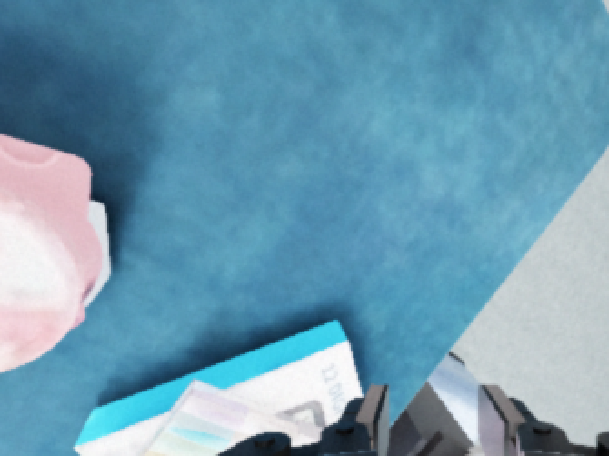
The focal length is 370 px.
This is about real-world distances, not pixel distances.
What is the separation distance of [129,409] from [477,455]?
0.30 meters

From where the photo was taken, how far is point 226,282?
25.9cm

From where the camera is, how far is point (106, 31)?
0.747 ft

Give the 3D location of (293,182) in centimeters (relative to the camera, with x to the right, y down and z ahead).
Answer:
(-0.1, -2.6, 25.0)

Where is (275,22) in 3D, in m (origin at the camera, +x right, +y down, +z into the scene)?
(-0.008, -0.108, 0.231)

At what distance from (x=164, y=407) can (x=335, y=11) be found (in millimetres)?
250

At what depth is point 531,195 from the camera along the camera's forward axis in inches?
10.58

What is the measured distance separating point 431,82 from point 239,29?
0.376 feet

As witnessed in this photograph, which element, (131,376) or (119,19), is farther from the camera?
(131,376)

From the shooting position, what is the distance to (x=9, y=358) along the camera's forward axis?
164 millimetres

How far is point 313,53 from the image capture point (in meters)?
0.24

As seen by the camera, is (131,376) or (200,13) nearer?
(200,13)

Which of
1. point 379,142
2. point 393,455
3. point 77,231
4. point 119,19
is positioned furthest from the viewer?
point 393,455

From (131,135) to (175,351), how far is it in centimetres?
13.0

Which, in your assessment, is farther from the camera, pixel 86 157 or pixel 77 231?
pixel 86 157

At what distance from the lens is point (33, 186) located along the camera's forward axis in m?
0.19

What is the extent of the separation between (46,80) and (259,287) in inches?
5.55

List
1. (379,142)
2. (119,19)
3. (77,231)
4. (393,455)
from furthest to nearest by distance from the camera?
1. (393,455)
2. (379,142)
3. (119,19)
4. (77,231)

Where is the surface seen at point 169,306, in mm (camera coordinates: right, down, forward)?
(-75, 52, 258)

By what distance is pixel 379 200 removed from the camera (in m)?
0.26

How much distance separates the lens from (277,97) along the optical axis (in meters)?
0.24

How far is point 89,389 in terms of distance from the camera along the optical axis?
0.868ft
